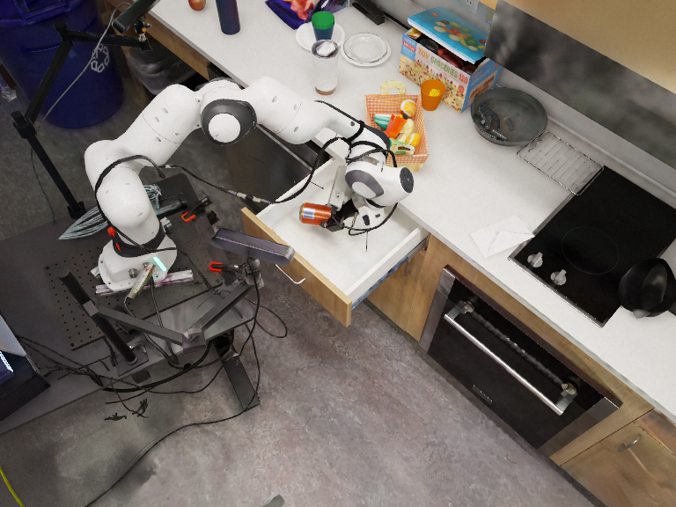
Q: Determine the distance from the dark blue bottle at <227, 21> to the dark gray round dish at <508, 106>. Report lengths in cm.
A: ~103 cm.
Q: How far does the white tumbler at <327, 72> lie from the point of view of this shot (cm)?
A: ~183 cm.
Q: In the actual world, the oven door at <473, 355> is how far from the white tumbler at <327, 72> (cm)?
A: ~105 cm.
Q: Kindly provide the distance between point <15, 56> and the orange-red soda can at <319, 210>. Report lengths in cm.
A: ~181 cm.
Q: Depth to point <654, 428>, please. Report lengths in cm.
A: ~149 cm.
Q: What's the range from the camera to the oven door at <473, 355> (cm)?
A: ~193 cm.
